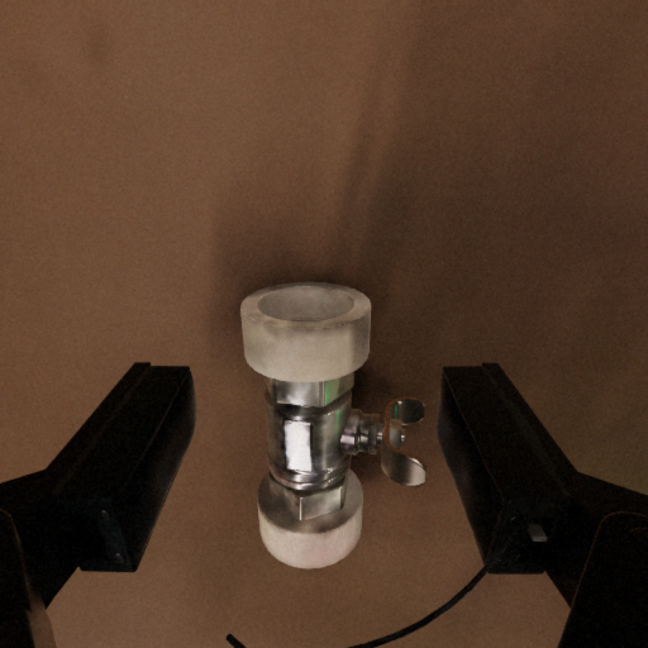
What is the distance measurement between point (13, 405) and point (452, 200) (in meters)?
0.199

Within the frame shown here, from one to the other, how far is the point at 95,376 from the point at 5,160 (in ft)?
0.282

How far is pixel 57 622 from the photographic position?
0.248 meters

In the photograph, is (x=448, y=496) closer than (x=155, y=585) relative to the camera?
Yes

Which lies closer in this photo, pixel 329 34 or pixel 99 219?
pixel 329 34

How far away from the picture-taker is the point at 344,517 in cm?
16.8

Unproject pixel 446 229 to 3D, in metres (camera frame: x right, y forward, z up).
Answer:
(0.045, 0.159, 0.034)

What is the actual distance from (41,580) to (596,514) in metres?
0.094

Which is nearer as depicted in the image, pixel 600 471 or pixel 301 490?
pixel 301 490

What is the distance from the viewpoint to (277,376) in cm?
13.6

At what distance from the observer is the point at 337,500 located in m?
0.167

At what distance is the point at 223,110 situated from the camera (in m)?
0.143

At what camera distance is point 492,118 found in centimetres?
14.5

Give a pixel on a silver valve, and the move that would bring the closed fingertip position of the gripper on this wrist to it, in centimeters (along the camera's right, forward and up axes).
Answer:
(313,453), offset (-0.1, 2.0, -3.0)

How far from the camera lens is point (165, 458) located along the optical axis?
0.095 meters

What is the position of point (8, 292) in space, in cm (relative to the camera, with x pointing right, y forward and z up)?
(-12.1, 16.8, 1.2)

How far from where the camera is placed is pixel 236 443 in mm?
198

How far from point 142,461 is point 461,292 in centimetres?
12.8
